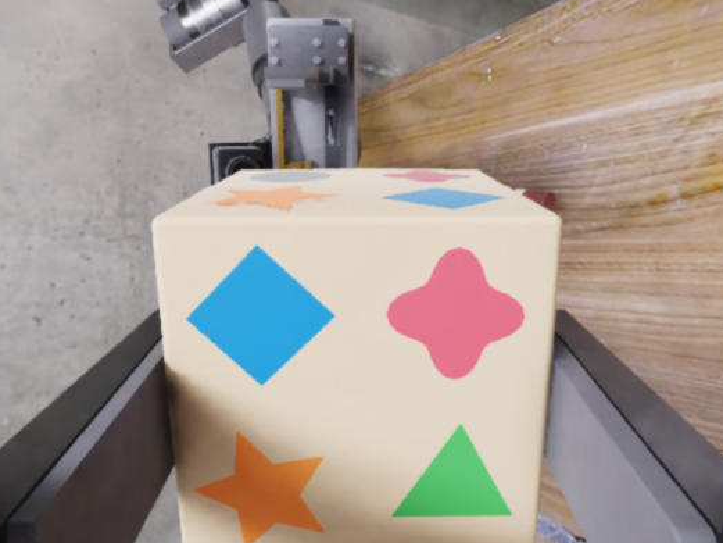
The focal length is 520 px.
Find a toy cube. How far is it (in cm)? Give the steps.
Pixel: (382, 410)
Opposite edges: (165, 365), (552, 361)
Size in pixels = √((552 - 165)² + (365 - 361)²) = 387 px
Real size ≈ 4.8 cm
Distance from the camera = focal length · real size / size in pixels = 520 · 4.8 / 387 = 6.4 cm
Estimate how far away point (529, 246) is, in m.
0.061
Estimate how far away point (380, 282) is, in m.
0.062
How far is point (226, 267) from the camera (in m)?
0.061
